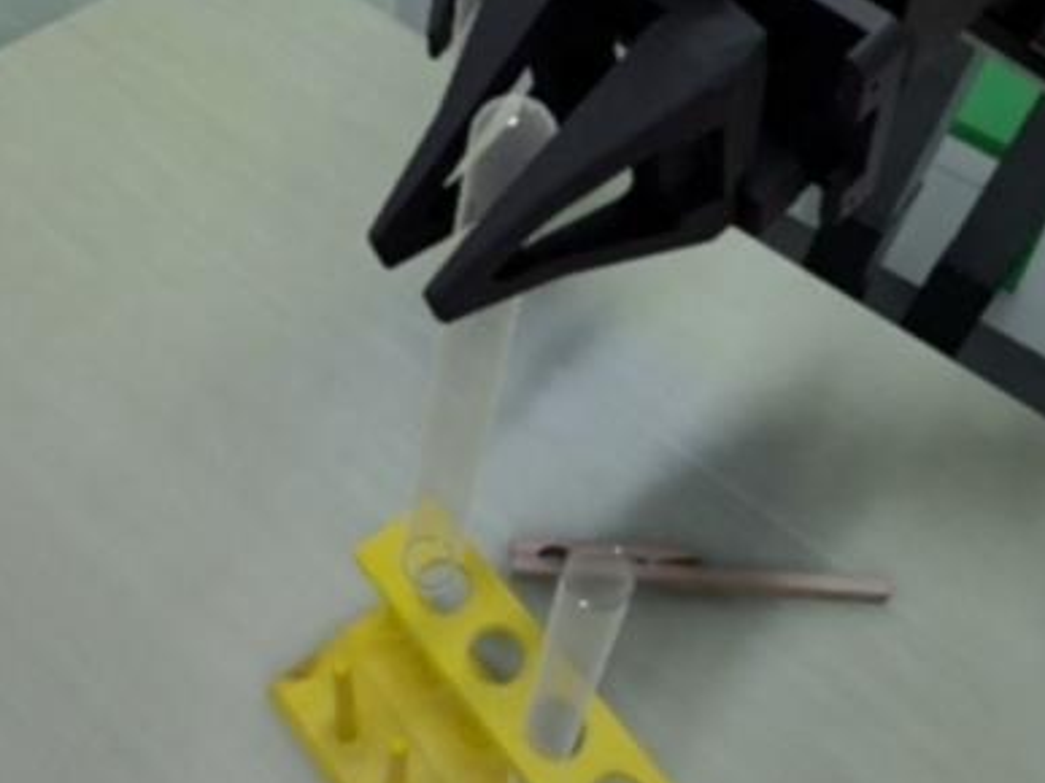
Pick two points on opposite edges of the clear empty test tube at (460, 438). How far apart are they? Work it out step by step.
Real size ~ 1.9 cm
Opposite edges: (421, 429), (485, 444)
Apparent size = sqrt((485 - 421)**2 + (444 - 429)**2) = 66 px
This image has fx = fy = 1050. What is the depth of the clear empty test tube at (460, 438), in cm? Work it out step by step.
Depth = focal length * real size / apparent size = 1050 * 1.9 / 66 = 30.2 cm
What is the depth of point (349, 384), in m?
0.572
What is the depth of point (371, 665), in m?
0.457
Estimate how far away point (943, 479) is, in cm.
55.4
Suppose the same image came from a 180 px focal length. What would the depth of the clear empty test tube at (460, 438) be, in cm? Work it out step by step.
Depth = focal length * real size / apparent size = 180 * 1.9 / 66 = 5.2 cm
